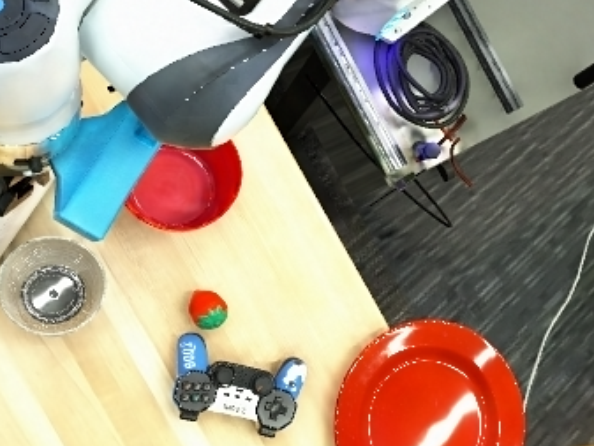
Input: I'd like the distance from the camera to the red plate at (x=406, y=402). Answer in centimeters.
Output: 106.1
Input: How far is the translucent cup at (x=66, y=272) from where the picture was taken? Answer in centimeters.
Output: 94.7
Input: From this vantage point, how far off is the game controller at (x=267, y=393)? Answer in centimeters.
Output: 98.4
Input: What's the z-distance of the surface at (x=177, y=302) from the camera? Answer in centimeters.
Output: 102.3
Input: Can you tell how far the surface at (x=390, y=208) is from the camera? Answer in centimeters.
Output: 218.5
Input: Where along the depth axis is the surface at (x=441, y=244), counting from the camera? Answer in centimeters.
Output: 219.7
